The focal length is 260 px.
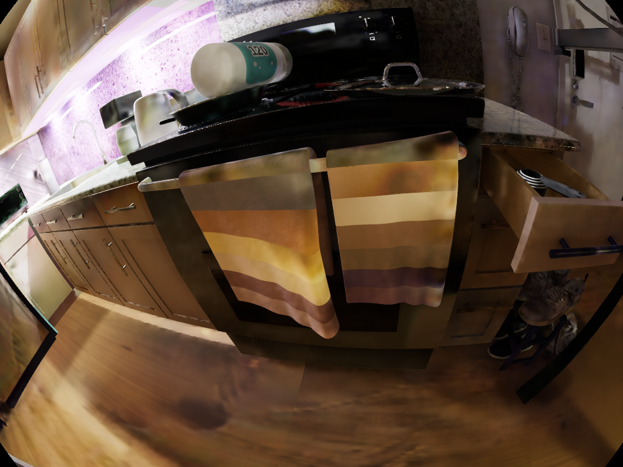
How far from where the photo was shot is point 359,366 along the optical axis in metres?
0.847

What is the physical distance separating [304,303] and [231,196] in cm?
23.0

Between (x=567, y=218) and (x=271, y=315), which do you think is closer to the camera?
(x=567, y=218)

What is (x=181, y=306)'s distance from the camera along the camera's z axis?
100.9 cm

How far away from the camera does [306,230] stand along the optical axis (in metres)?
0.360

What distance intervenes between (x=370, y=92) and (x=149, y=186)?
0.464m

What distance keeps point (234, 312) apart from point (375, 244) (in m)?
0.523

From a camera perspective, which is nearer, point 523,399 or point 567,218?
point 567,218

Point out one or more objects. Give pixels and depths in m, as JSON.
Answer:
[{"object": "pot lid", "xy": [415, 89], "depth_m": 0.295}, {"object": "canister", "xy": [231, 69], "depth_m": 0.410}, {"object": "striped dish towel", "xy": [263, 224], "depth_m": 0.402}]

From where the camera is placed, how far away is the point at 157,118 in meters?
0.709

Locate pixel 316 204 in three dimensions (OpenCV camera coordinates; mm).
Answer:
(9, -49, 426)

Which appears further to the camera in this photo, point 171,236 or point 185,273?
point 185,273

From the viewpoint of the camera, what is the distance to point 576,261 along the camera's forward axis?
0.238 m

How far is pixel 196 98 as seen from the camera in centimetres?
81.8

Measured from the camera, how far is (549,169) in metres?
0.376

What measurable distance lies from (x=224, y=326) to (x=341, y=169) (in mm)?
713

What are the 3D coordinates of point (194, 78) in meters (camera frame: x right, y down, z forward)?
(-0.248, -0.329, 0.440)

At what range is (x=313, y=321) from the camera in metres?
0.479
